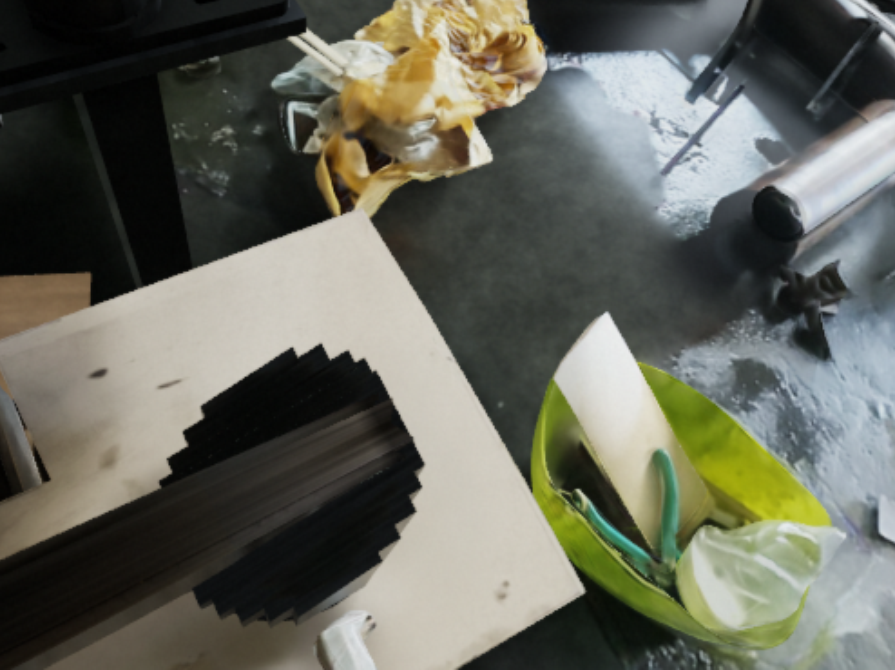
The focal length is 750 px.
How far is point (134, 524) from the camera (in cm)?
23.8
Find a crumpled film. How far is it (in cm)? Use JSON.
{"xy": [317, 91], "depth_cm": 96.5}
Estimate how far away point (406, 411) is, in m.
0.352
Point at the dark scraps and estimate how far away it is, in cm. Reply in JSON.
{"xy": [814, 343], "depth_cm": 96.0}
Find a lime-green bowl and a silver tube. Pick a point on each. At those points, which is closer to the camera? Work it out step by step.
Lime-green bowl: pixel (644, 516), depth ~ 75.9 cm
Silver tube: pixel (805, 209), depth ~ 99.0 cm
Compare the depths: 75.9 < 99.0
Closer to the camera: lime-green bowl
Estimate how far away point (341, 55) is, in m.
0.981
